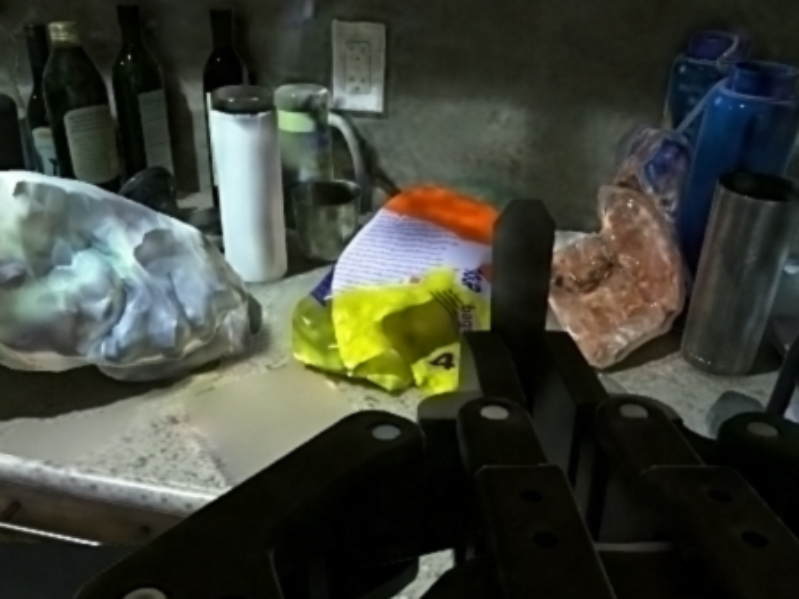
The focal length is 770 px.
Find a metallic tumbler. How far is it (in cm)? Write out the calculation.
Location: (733, 287)
Opposite edges: (702, 370), (767, 175)
Span in pixels = √((767 − 702)² + (370 − 175)²) = 206 px
True span ≈ 19.7 cm
Distance = focal length × true span ÷ span in pixels = 770 × 19.7 ÷ 206 = 73.6 cm
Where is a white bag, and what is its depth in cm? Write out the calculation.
Location: (129, 287)
Opposite edges: (60, 370), (82, 181)
Span in pixels = √((82 − 60)² + (370 − 181)²) = 190 px
True span ≈ 17.3 cm
Distance = focal length × true span ÷ span in pixels = 770 × 17.3 ÷ 190 = 70.1 cm
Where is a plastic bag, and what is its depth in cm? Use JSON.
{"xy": [632, 286], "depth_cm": 80.8}
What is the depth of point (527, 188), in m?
1.057
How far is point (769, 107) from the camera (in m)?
0.715
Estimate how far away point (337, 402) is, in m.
0.722
